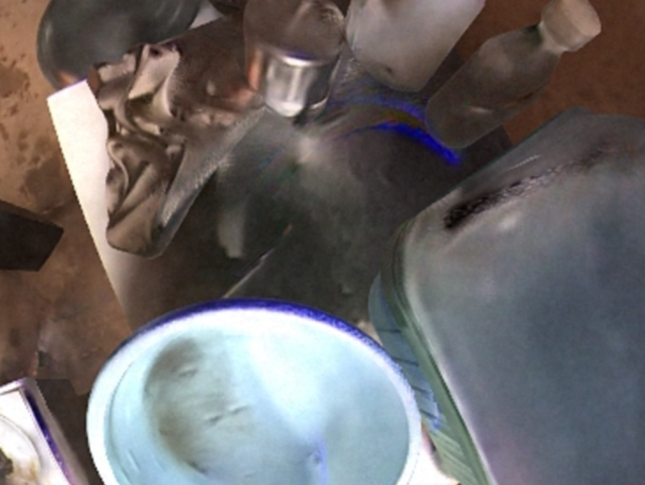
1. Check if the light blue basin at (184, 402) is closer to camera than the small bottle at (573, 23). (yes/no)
No
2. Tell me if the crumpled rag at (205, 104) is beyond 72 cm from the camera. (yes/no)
No
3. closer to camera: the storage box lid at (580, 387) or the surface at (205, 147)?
The storage box lid at (580, 387)
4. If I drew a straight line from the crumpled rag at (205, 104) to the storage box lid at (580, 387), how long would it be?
Around 36.7 cm
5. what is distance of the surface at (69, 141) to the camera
Around 35.2 cm
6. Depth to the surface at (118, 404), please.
Around 26.9 cm
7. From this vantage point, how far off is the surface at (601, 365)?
Around 18.8 cm
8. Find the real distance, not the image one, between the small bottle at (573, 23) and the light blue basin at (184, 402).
Around 43.7 cm
